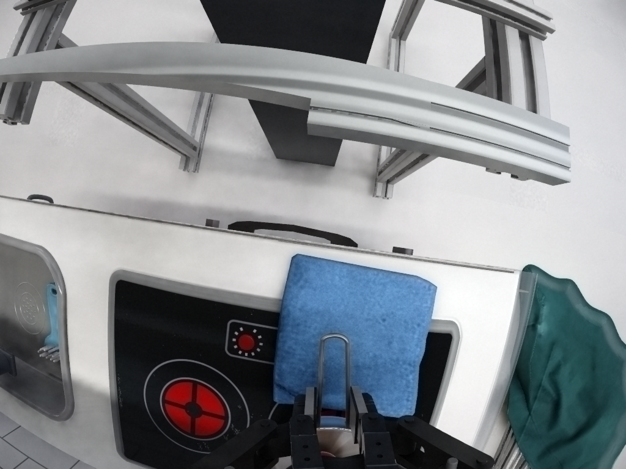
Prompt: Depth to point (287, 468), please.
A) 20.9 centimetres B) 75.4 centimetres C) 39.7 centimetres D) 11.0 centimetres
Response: D

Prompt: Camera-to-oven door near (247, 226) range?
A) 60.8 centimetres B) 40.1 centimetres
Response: B

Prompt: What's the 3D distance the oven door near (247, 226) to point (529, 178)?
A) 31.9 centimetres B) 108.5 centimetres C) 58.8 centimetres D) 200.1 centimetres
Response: A

